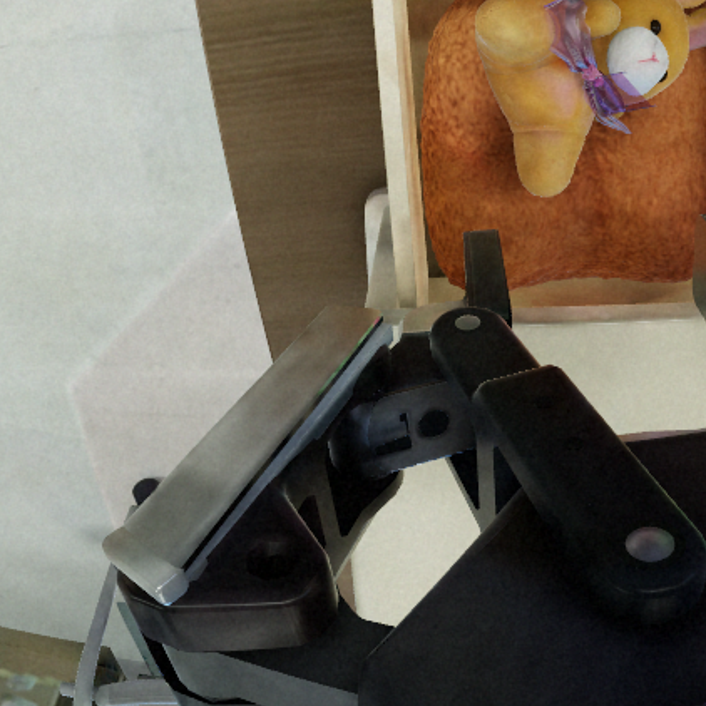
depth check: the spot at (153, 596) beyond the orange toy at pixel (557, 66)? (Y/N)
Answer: N
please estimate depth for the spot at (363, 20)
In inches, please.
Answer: 10.4
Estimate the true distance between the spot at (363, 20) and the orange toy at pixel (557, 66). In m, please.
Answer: 0.104
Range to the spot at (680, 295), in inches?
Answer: 10.0
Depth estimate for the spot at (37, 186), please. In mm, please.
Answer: 1102
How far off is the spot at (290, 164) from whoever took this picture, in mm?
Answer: 298
